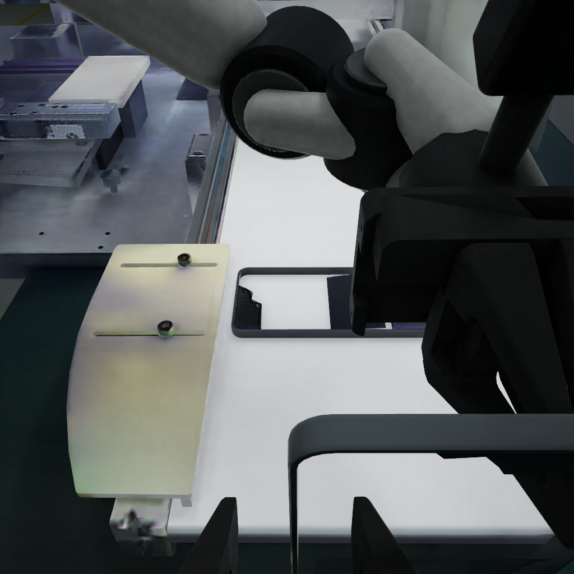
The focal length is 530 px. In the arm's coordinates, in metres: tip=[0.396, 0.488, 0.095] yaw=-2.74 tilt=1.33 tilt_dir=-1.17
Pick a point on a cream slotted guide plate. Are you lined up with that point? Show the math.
Cream slotted guide plate: at (163, 390)
Where the gripper would land if lowered straight down: (295, 553)
Gap right in the picture ≈ -0.080 m
Gap up in the picture ≈ 0.154 m
Picture right, in the arm's axes = (cos(yaw), sin(yaw)) = (cos(-2.74), sin(-2.74)) = (-0.920, -0.391)
Picture up, in the arm's axes = (-sin(yaw), cos(yaw)) = (0.391, -0.920)
Move = gap right × picture right + gap up × picture up = -0.080 × (-0.920, -0.391) + 0.154 × (0.391, -0.920) = (0.134, -0.110) m
Target = tip + move = (0.396, 0.488) + (0.134, -0.110) = (0.530, 0.378) m
Distance to move = √(0.134² + (-0.110)²) = 0.173 m
Lined up (within 0.02 m)? 0.173 ≥ 0.02, so no
